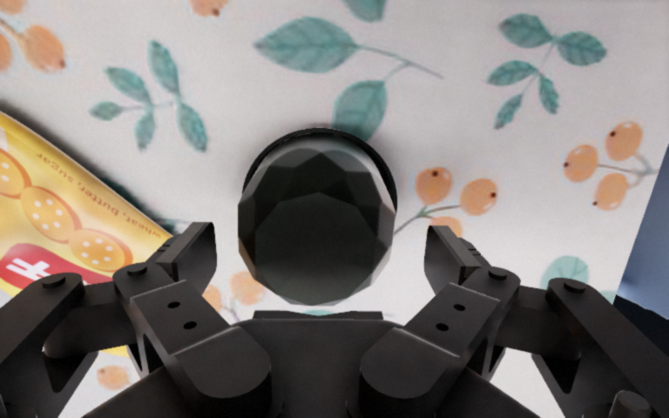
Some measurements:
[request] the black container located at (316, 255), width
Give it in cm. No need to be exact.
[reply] About 7 centimetres, judging by the image.
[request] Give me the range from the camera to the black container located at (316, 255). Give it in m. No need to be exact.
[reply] Around 0.15 metres.
